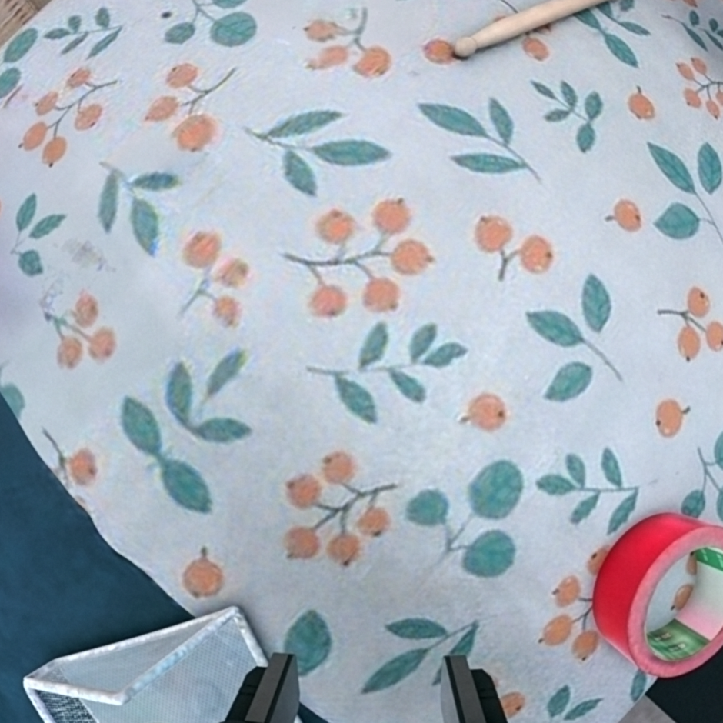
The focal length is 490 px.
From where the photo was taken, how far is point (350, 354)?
269 millimetres

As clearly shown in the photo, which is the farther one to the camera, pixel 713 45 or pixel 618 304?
pixel 713 45

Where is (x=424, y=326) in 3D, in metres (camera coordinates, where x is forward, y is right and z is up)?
(0.272, 0.035, 0.020)

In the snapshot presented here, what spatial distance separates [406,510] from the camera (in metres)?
0.26

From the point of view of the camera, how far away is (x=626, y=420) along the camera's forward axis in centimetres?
27.2

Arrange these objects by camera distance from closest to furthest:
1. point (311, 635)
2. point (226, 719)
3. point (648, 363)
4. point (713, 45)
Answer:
point (226, 719) < point (311, 635) < point (648, 363) < point (713, 45)

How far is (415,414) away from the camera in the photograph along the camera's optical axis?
268 millimetres

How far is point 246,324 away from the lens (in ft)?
0.88

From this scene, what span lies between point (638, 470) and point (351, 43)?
339mm

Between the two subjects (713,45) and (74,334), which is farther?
(713,45)

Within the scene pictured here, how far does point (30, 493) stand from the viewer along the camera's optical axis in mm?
255

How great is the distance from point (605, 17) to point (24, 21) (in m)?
0.57

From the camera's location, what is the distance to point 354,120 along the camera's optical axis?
28.0 cm

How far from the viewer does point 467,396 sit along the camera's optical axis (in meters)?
0.27

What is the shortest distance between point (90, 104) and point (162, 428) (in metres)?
0.23

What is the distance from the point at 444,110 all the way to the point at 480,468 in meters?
0.22

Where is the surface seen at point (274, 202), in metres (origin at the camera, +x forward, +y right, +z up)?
(0.274, -0.051, 0.093)

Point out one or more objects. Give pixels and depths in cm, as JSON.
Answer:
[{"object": "red tape roll", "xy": [651, 553], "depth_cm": 22.8}, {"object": "white wire mesh tray", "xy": [176, 660], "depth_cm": 19.4}]
